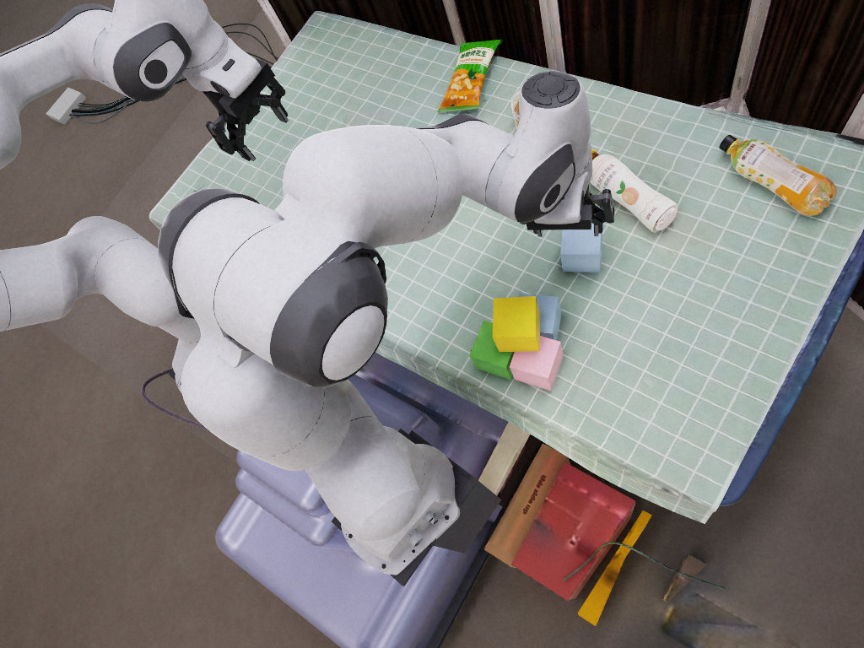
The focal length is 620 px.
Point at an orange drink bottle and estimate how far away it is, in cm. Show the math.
Location: (805, 185)
Opposite edges: (729, 146), (829, 204)
Size in pixels = sqrt((829 - 729)^2 + (204 - 146)^2) = 116 px
Actual size: about 19.6 cm
Distance from the camera = focal length * actual size / size in pixels = 620 * 19.6 / 116 = 104.8 cm
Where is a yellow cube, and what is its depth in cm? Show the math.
Location: (519, 324)
Opposite edges: (492, 324), (539, 324)
Size in pixels = 539 - 492 = 47 px
Actual size: about 8.2 cm
Distance from the camera = focal length * actual size / size in pixels = 620 * 8.2 / 47 = 108.2 cm
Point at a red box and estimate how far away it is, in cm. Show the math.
Location: (561, 531)
Opposite edges: (544, 586), (601, 482)
Size in pixels = sqrt((601 - 544)^2 + (586 - 482)^2) = 119 px
Actual size: about 25.0 cm
Distance from the camera = focal length * actual size / size in pixels = 620 * 25.0 / 119 = 130.3 cm
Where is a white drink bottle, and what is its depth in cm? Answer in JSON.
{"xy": [632, 193], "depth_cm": 113.4}
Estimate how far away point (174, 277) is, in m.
0.519
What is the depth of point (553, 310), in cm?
107.0
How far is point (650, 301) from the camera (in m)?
1.104
